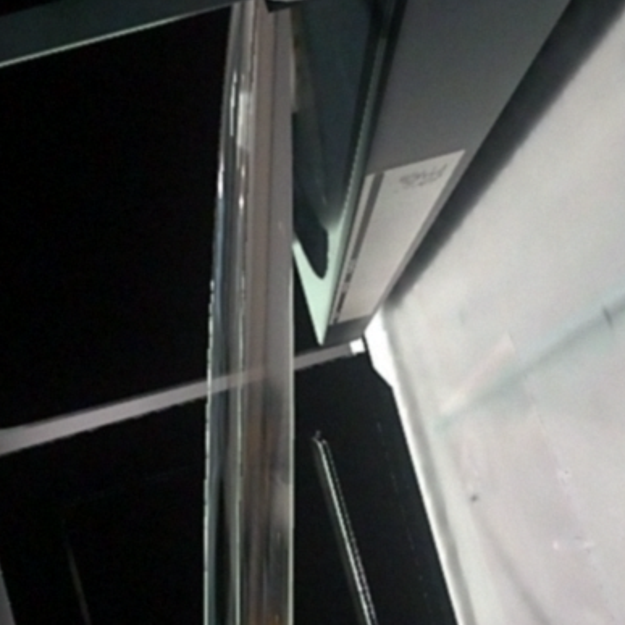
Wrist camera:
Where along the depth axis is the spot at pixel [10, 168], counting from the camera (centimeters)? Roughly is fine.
The depth is 53 centimeters.

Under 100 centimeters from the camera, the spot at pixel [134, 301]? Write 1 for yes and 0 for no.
1

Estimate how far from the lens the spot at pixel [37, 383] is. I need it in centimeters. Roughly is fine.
The spot at pixel [37, 383] sits about 50 centimeters away.

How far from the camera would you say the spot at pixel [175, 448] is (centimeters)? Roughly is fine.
50 centimeters, roughly.

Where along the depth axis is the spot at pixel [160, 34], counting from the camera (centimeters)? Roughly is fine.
Roughly 55 centimeters from the viewpoint.

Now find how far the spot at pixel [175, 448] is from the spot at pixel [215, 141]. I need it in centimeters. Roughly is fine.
Straight line: 23 centimeters.

